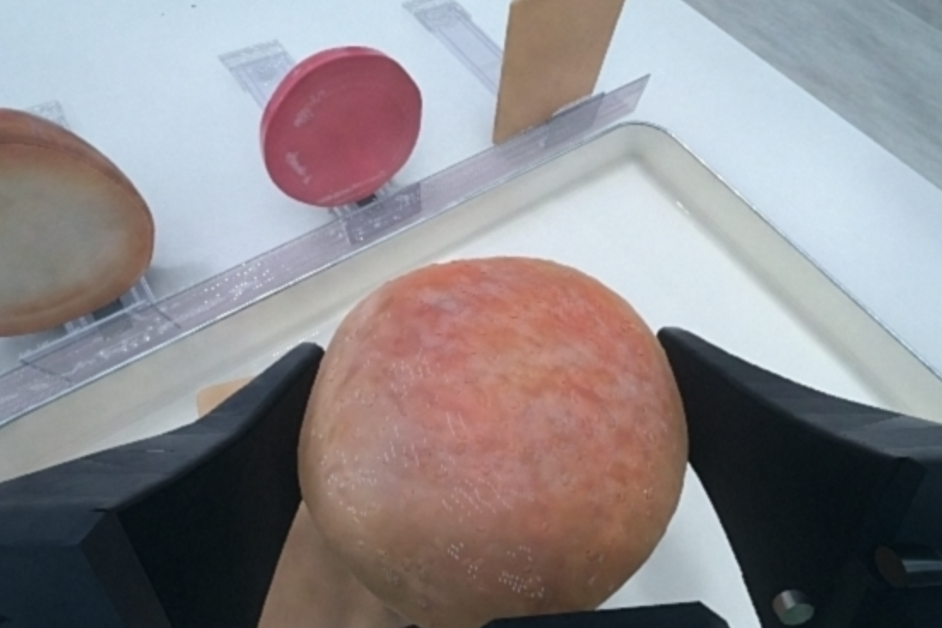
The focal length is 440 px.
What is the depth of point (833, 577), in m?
0.07
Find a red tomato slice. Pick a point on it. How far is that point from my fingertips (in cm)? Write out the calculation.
Where the fingertips would meet: pixel (497, 368), depth ≈ 12.4 cm
Red tomato slice: pixel (354, 139), depth ≈ 20.6 cm
Forward = object depth − fingertip depth = 20.6 − 12.4 = 8.2 cm
Right of the fingertips ≈ -6.8 cm
Down from the fingertips ≈ -9.3 cm
Straight-line distance = √(forward² + right² + down²) = √(8.2² + (-6.8)² + (-9.3)²) = 14.1 cm
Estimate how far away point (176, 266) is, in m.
0.22
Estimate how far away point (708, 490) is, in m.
0.10
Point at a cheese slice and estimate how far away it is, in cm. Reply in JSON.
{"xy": [551, 41], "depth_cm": 23.9}
